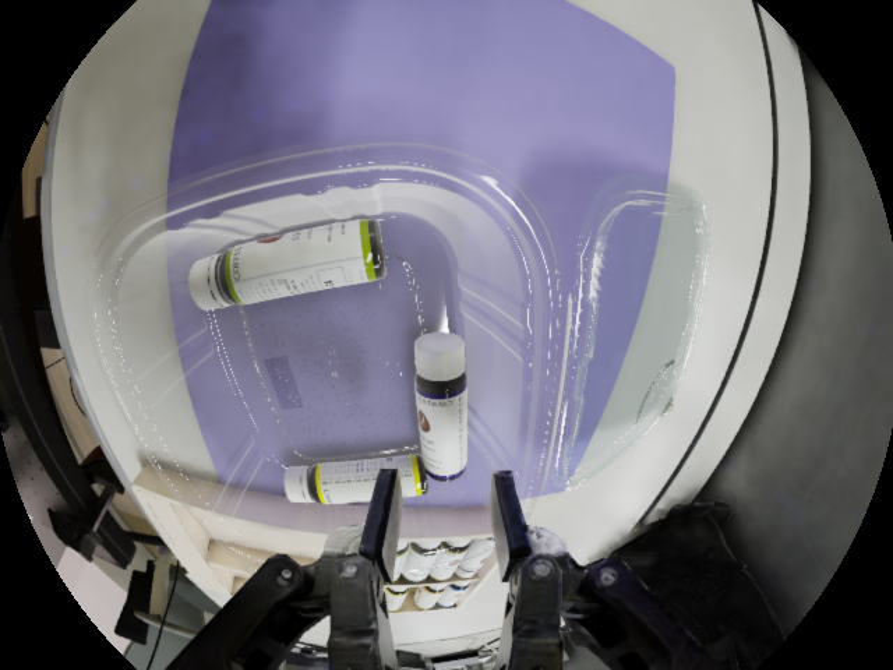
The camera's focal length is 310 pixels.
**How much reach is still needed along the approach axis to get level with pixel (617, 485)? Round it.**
Around 4 inches

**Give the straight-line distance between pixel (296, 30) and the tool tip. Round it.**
Around 8 inches

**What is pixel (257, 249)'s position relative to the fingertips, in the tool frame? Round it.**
Left by 3 inches, up by 3 inches and forward by 1 inch

